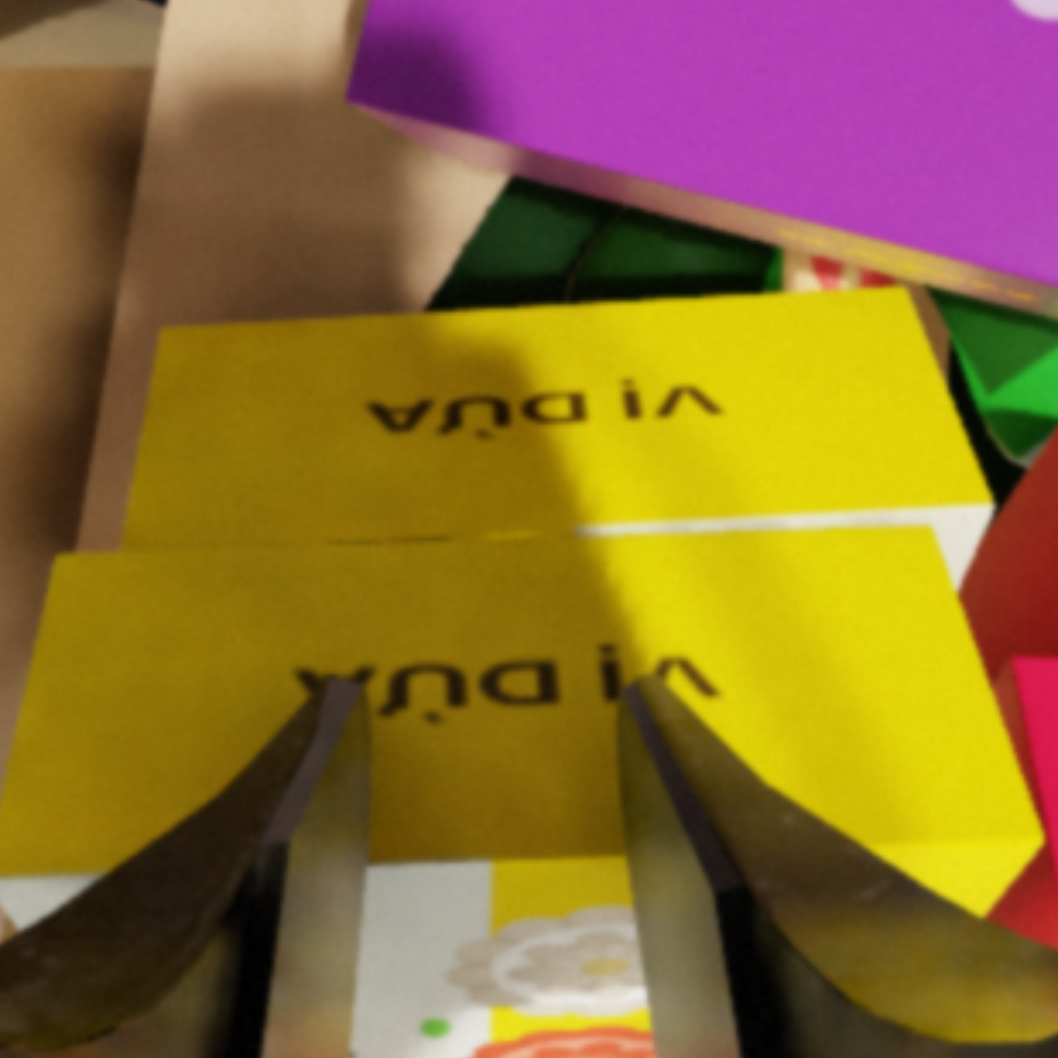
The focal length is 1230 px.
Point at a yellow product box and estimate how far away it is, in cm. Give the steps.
Pixel: (392, 429)
Endpoints: (148, 401), (968, 441)
Apparent size = sqrt((968 - 148)**2 + (441 - 401)**2) = 821 px
Real size ~ 13.4 cm
Depth = focal length * real size / apparent size = 1230 * 13.4 / 821 = 20.1 cm
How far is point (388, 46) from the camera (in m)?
0.168
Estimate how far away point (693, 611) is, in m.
0.177
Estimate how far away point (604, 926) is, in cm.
17.0
